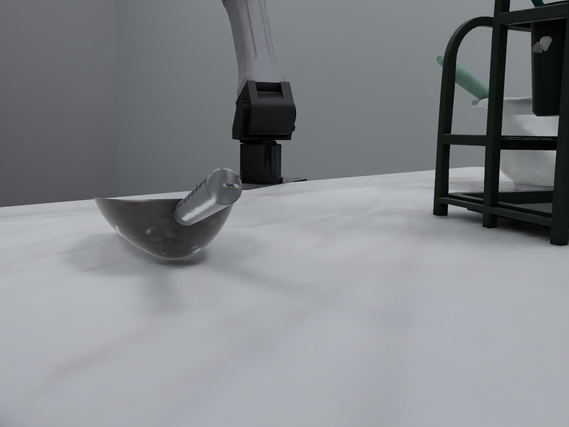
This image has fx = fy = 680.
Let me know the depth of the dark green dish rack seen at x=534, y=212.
59.9 cm
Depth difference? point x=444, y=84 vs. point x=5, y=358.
41.7 cm
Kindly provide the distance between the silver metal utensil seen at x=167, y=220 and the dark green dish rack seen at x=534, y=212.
33.6 cm
